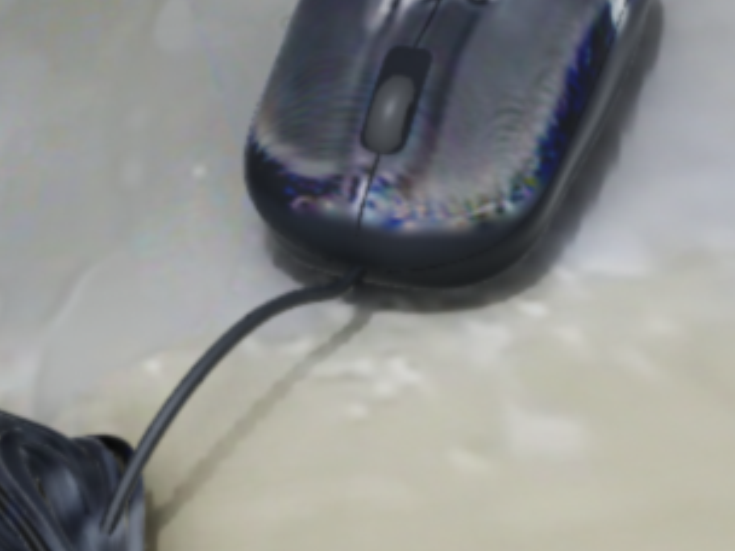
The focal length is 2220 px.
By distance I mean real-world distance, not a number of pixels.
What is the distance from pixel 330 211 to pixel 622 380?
5.7cm

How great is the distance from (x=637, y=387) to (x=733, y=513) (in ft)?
0.101

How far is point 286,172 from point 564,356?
58 mm

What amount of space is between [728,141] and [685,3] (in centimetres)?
4.2

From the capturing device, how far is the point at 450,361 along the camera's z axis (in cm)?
37.6

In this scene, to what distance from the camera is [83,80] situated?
1.448 feet

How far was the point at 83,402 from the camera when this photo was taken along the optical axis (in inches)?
14.96

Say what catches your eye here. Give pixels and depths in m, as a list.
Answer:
- black mouse [417, 78]: 0.383 m

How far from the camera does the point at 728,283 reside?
14.99 inches

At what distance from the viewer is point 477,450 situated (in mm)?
361

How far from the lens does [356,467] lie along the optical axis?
1.188 feet

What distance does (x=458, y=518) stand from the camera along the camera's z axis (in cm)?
35.2

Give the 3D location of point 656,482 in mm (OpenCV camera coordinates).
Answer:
(46, 33, 352)

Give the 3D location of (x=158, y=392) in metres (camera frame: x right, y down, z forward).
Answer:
(-0.035, 0.020, 0.379)

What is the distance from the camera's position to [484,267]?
14.93 inches
